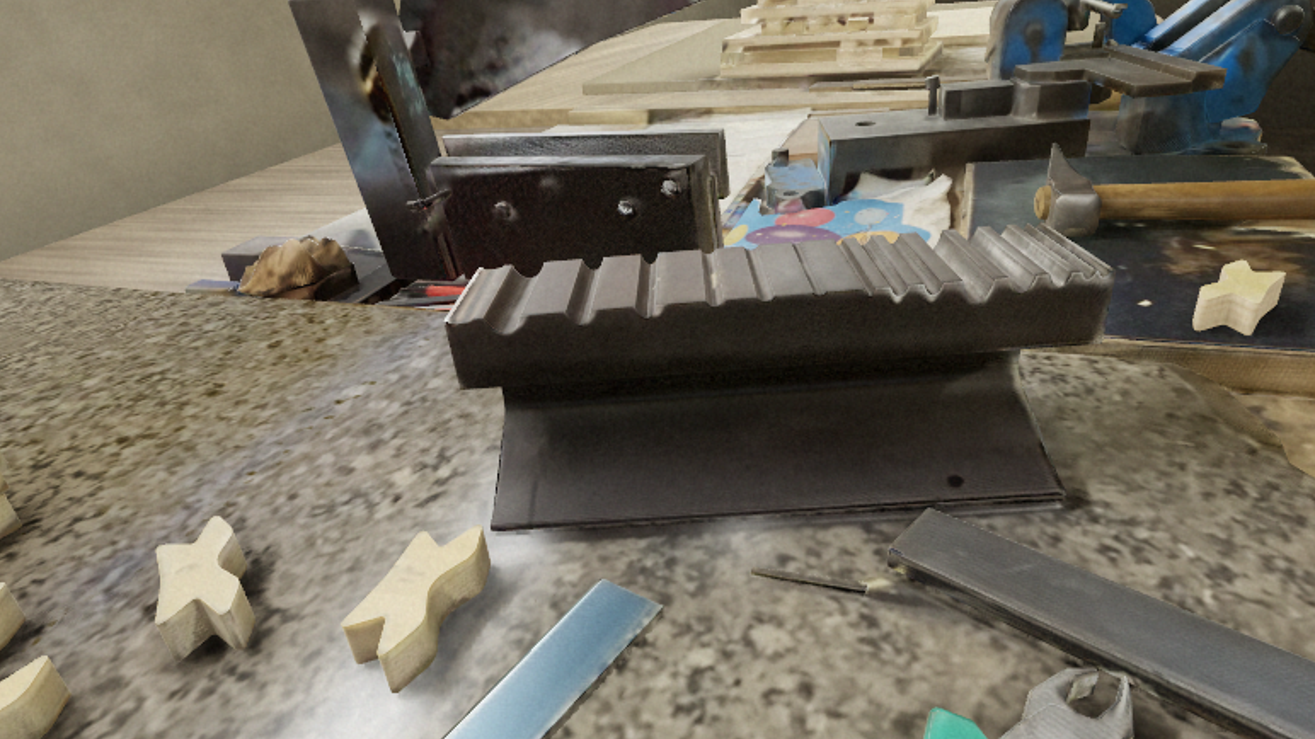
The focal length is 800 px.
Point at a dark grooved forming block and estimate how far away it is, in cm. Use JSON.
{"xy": [883, 344], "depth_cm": 29.8}
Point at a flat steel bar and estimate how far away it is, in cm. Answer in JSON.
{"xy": [1157, 635], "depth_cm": 22.2}
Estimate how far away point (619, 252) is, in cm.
52.8
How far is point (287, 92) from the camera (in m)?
1.120
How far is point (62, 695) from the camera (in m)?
0.246
